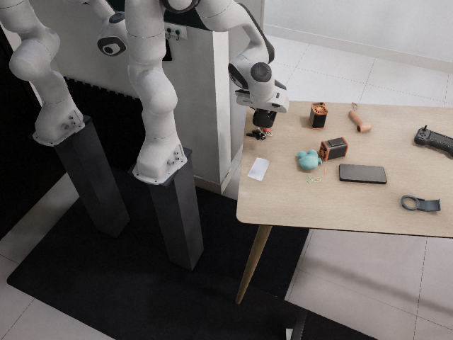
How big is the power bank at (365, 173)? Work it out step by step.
Real size: about 17.7 cm
Opposite edges: (339, 172), (385, 175)
Size in pixels = sqrt((385 - 339)^2 + (175 - 172)^2) = 46 px
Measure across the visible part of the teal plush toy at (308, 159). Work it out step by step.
Real size: about 9.1 cm
Opposite edges: (298, 161), (320, 158)
Size in pixels = sqrt((320 - 298)^2 + (161 - 158)^2) = 22 px
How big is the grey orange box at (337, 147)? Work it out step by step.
Real size: about 11.8 cm
Opposite edges: (319, 152), (348, 145)
Size in pixels = sqrt((348 - 319)^2 + (152 - 145)^2) = 30 px
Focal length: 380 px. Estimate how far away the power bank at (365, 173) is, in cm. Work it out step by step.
Distance = focal length * real size / size in pixels = 380 * 17.7 / 46 = 146.2 cm
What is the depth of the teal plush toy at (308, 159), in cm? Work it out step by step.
Distance = focal length * real size / size in pixels = 380 * 9.1 / 22 = 157.2 cm
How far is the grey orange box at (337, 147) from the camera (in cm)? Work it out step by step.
Distance = focal length * real size / size in pixels = 380 * 11.8 / 30 = 149.5 cm
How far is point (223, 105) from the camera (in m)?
1.947
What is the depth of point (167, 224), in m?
1.769
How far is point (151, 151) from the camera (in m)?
1.371
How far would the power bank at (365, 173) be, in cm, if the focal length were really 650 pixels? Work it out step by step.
Distance = focal length * real size / size in pixels = 650 * 17.7 / 46 = 250.1 cm
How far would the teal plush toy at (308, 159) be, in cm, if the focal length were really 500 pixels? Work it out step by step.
Distance = focal length * real size / size in pixels = 500 * 9.1 / 22 = 206.8 cm
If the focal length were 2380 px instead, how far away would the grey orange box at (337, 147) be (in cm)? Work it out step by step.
Distance = focal length * real size / size in pixels = 2380 * 11.8 / 30 = 936.1 cm
